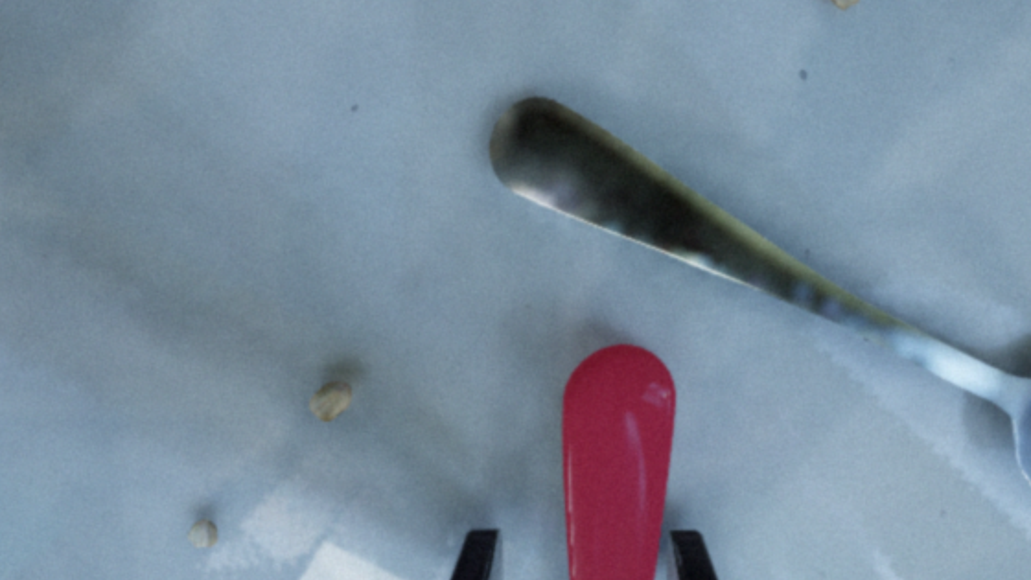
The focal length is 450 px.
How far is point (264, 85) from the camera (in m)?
0.085
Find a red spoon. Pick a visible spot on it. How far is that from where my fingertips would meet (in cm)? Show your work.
Where the fingertips would meet: pixel (582, 566), depth ≈ 9.9 cm
Red spoon: pixel (613, 494), depth ≈ 8.8 cm
Ahead = object depth - fingertip depth = 8.8 - 9.9 = -1.1 cm
Right of the fingertips ≈ 0.6 cm
Down from the fingertips ≈ -2.2 cm
Straight-line distance = √(ahead² + right² + down²) = √((-1.1)² + 0.6² + (-2.2)²) = 2.5 cm
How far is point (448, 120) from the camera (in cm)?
8.4
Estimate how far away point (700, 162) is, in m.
0.085
